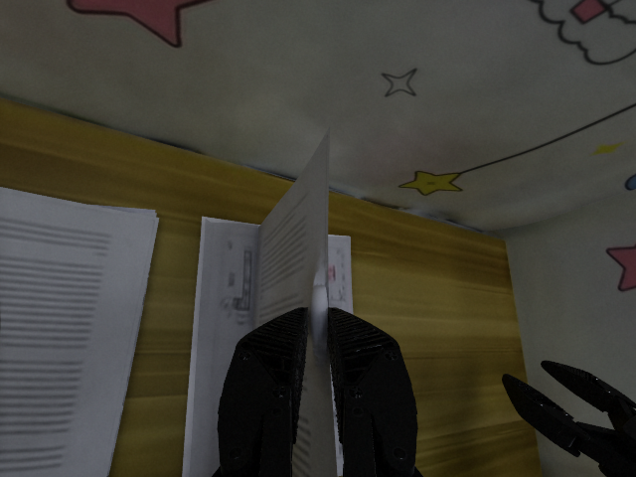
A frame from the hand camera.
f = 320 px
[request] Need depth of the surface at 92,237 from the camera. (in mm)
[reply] 318
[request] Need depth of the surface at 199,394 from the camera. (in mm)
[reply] 331
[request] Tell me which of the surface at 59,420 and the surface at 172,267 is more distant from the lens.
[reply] surface at 172,267
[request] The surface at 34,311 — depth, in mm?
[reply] 281
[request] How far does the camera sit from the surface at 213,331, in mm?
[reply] 353
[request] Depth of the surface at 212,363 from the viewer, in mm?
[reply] 344
